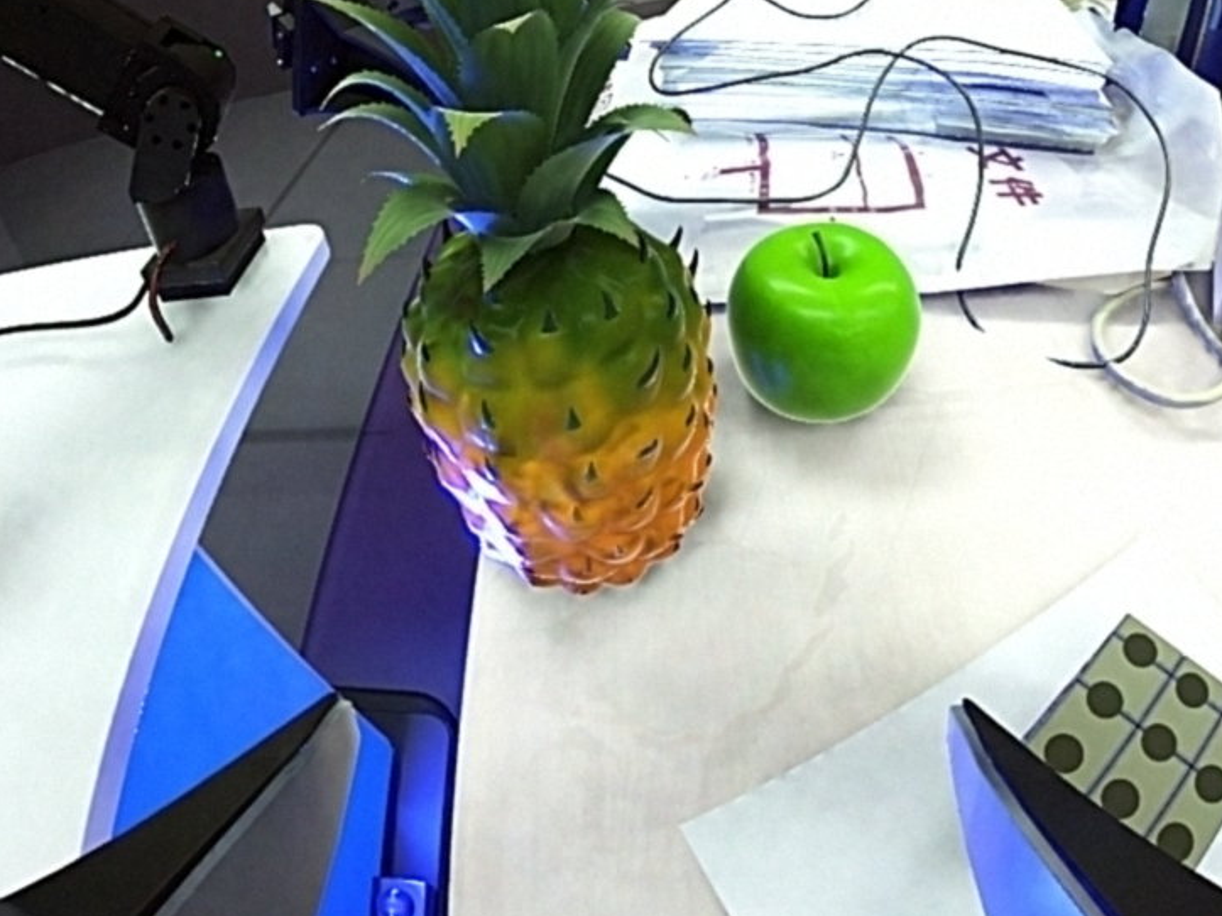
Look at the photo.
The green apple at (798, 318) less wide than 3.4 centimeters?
no
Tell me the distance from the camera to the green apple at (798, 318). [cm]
The camera depth at the green apple at (798, 318) is 26.5 centimeters.
